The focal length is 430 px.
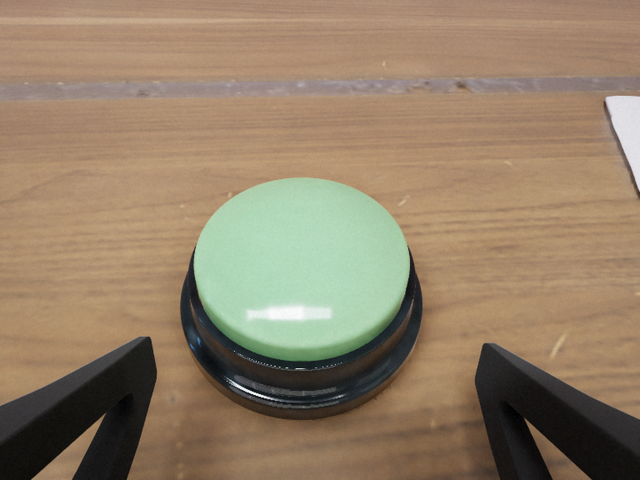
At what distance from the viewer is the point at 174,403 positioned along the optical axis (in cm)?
14.0

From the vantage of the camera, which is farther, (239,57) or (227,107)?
(239,57)

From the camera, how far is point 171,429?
0.443 ft

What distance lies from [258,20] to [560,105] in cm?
22.4

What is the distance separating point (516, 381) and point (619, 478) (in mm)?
31

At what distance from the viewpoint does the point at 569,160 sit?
23.1 cm

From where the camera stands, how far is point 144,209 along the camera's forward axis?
0.645ft

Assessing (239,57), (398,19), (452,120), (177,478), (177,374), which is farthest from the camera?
(398,19)

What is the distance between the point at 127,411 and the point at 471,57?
0.30 m

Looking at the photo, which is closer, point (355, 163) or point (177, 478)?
point (177, 478)

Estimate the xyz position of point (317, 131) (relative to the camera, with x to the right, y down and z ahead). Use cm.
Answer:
(-0.1, -6.1, 24.0)

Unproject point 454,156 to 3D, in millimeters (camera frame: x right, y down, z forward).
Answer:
(72, -45, 230)

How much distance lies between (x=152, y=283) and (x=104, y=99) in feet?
0.47

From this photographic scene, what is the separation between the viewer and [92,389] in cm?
8.5

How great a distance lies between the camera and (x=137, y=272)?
174 mm

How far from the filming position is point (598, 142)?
0.24 metres

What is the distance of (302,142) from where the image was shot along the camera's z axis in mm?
233
